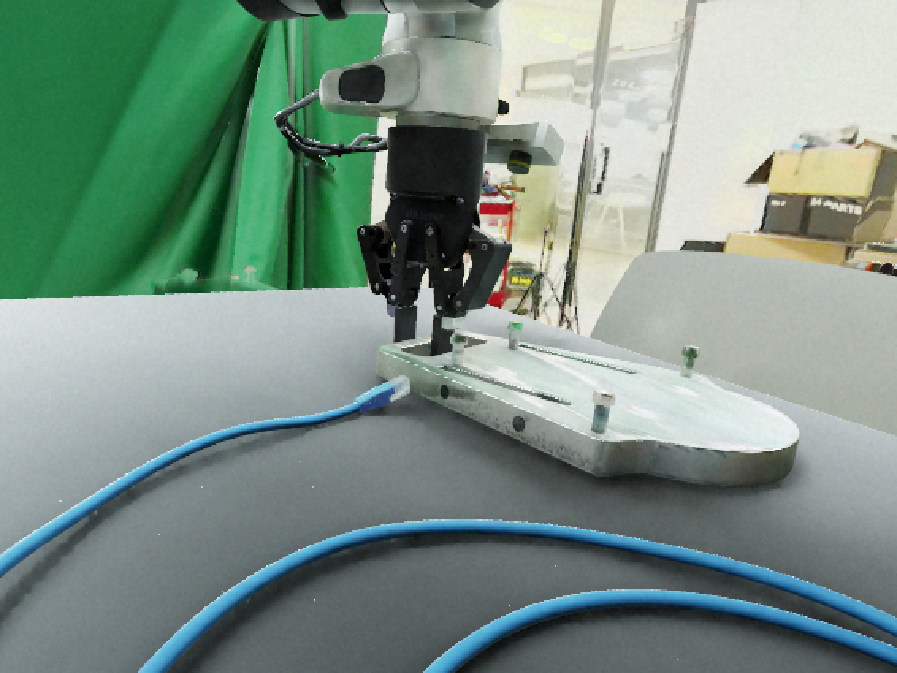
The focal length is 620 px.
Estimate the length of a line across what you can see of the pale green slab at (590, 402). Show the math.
Real size ≈ 27.7 cm
Edge pixels: (375, 371), (800, 433)
Size in the image = √((800 - 375)² + (433 - 371)²) = 429 px
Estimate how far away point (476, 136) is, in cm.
44.3
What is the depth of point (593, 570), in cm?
25.4
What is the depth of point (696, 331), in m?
0.882
